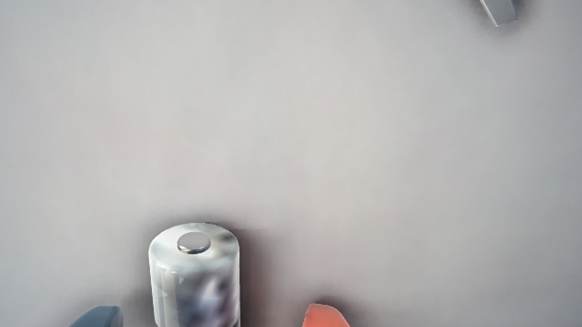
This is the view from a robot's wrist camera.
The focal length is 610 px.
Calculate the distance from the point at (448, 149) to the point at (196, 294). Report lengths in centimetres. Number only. 4.4
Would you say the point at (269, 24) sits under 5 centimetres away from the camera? No.
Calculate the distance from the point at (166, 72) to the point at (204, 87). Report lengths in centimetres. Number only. 0.6
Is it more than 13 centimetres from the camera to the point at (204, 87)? No.
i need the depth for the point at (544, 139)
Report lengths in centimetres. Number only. 9.3
